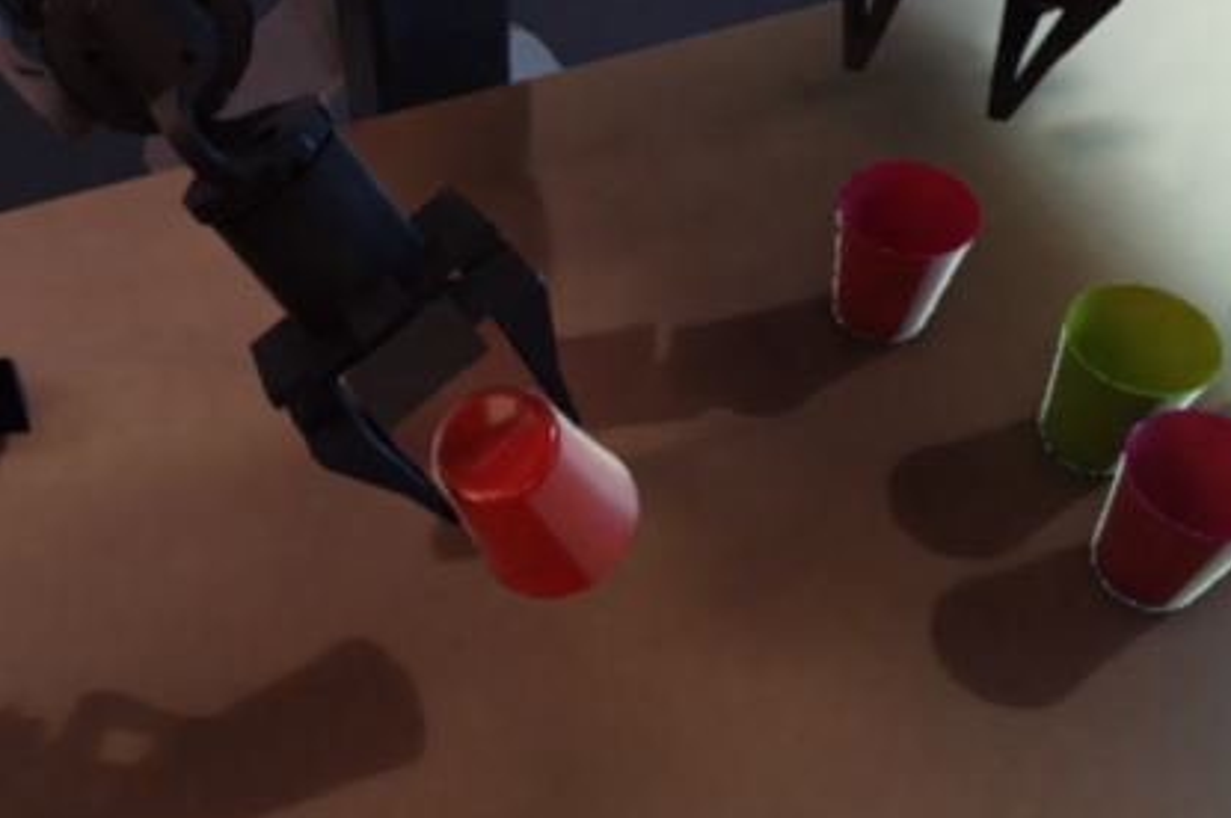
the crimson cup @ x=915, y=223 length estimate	9.8cm
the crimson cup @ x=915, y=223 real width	6.6cm
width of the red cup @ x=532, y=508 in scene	6.5cm
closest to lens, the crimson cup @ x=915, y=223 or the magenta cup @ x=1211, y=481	the magenta cup
